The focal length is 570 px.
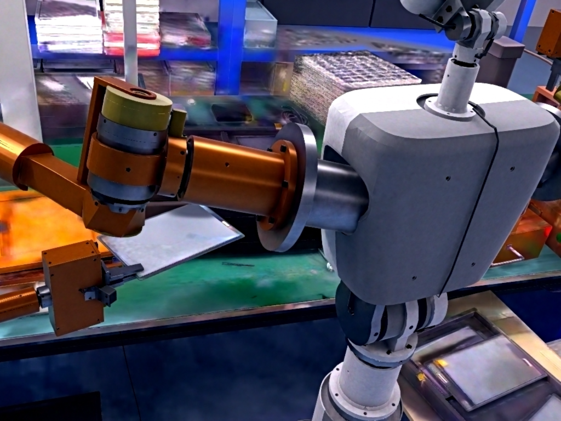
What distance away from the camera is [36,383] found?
192.2cm

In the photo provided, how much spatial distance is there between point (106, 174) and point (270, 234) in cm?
21.8

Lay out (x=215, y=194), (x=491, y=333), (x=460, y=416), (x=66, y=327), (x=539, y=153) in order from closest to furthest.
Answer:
1. (x=215, y=194)
2. (x=539, y=153)
3. (x=66, y=327)
4. (x=460, y=416)
5. (x=491, y=333)

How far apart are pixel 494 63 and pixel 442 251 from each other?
739mm

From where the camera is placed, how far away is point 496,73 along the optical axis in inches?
53.05

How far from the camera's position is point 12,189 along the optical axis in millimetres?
1543

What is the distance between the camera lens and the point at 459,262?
821 mm

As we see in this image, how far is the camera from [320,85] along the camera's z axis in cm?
209.1

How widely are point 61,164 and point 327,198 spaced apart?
339mm

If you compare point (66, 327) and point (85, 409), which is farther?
point (85, 409)

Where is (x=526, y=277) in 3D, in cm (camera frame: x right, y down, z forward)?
(65.0, 17.7, 150.2)

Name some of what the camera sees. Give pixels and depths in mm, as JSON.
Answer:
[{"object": "screen panel", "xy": [493, 359], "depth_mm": 1427}, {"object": "flat panel", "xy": [428, 351], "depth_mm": 1427}]

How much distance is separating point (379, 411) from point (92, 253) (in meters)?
0.575

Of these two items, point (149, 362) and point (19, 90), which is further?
point (149, 362)

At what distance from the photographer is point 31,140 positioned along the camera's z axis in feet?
2.377

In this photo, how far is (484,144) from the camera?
0.700 metres

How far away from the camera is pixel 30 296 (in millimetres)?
913

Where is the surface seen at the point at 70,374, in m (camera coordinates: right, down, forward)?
(-0.729, 0.567, 1.969)
